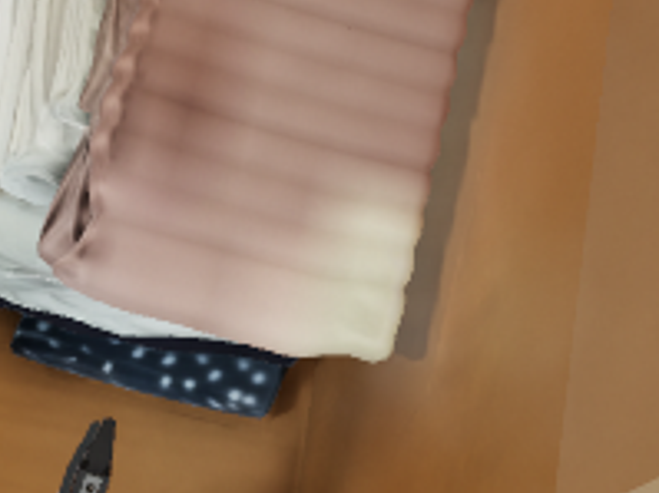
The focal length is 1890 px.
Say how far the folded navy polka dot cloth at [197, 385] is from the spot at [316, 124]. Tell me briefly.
About 0.38 m, straight-line.

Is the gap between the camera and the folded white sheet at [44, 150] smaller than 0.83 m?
no

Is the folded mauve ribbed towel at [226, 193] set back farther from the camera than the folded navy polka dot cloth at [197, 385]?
no

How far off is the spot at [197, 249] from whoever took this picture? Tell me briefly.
About 1.19 m from the camera.

